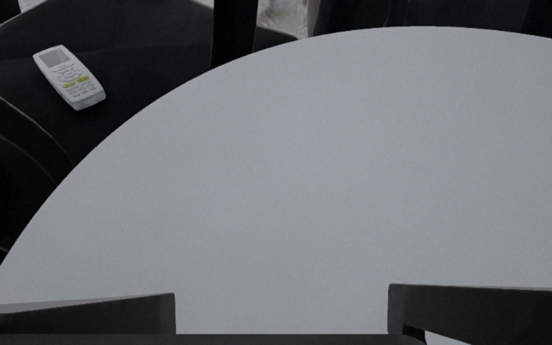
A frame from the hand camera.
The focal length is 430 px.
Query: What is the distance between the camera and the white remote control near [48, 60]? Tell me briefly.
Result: The white remote control near [48, 60] sits about 0.625 meters away.
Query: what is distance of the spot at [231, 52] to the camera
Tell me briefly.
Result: It's about 0.488 meters away.
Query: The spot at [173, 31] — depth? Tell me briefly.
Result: Its depth is about 0.751 meters.
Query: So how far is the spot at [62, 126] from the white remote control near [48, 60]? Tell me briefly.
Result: It comes to 0.126 meters.
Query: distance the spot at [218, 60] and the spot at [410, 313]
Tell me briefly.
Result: Somewhere around 0.436 meters.
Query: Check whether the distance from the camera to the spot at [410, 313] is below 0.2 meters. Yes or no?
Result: Yes.
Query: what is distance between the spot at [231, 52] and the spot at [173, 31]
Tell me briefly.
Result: 0.313 meters or so.
